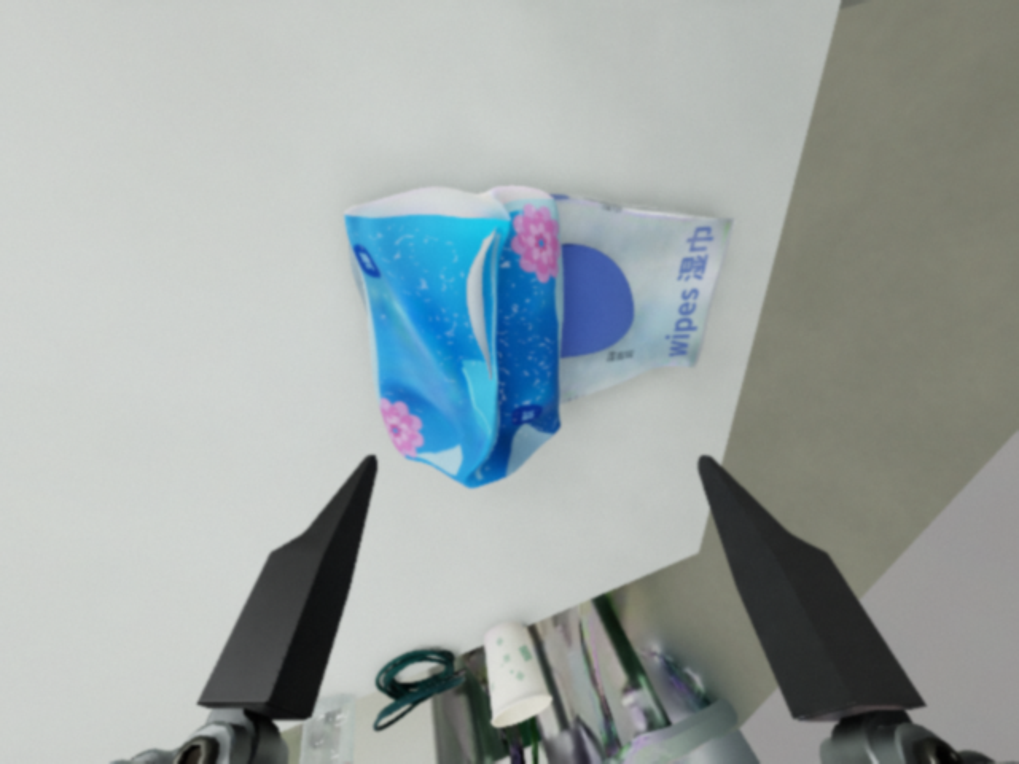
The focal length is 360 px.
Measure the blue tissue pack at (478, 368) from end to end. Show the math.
True size ≈ 14.6 cm
Edges: (446, 188), (498, 480)
Size in pixels = √((498 − 446)² + (480 − 188)²) = 297 px
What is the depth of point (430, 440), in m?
0.201
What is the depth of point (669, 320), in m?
0.249
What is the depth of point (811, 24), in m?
0.192
